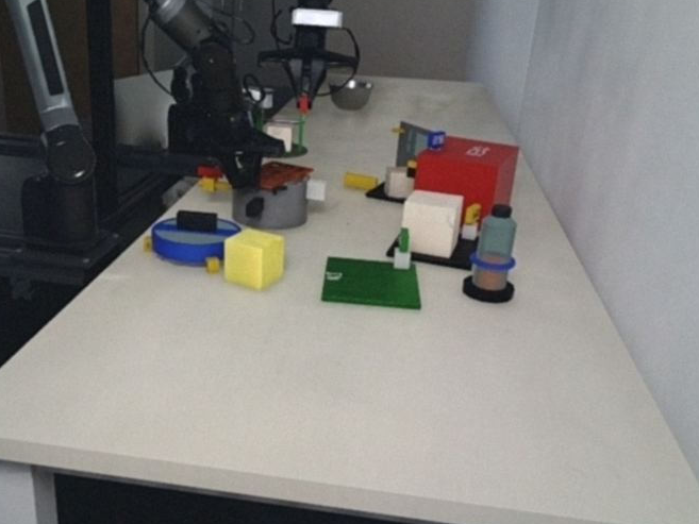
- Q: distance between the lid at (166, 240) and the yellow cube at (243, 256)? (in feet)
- It comes to 0.4 ft.
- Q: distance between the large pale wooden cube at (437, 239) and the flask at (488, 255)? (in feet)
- It comes to 0.5 ft.
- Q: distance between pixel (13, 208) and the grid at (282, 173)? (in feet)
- It comes to 1.5 ft.
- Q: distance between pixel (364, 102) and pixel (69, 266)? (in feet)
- It comes to 5.0 ft.
